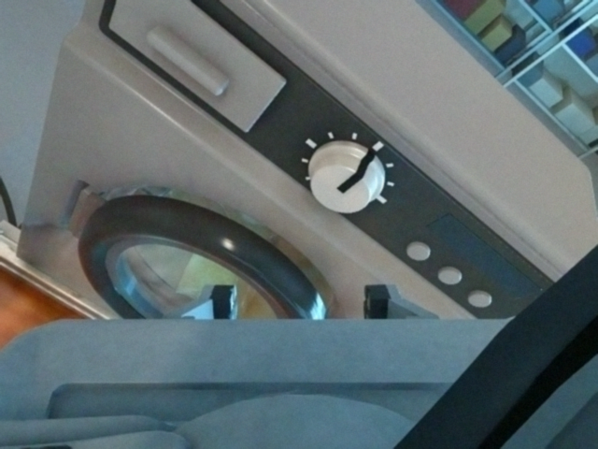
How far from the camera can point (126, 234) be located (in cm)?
36.0

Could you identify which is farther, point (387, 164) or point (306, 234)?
point (306, 234)

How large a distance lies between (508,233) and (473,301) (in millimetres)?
71

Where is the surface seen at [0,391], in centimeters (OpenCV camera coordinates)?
(-8.3, 4.6, 12.5)

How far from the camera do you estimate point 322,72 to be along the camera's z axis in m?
0.25

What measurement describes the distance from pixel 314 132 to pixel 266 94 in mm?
37

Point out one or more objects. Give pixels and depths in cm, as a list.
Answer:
- washing machine dial (340,163): 27.0 cm
- washing machine soap drawer (212,76): 25.9 cm

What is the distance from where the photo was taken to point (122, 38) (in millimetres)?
276

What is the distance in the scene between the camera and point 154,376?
0.14 m

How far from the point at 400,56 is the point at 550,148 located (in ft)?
0.54

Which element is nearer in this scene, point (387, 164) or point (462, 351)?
point (462, 351)

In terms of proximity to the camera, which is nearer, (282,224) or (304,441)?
(304,441)

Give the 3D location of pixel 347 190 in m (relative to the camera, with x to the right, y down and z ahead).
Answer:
(0.030, -0.021, 0.280)

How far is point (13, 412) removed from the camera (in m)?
0.12

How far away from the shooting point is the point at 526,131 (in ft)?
1.14

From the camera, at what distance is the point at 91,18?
0.908 ft

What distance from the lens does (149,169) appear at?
13.11 inches

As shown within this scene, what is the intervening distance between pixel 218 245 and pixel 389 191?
130 millimetres
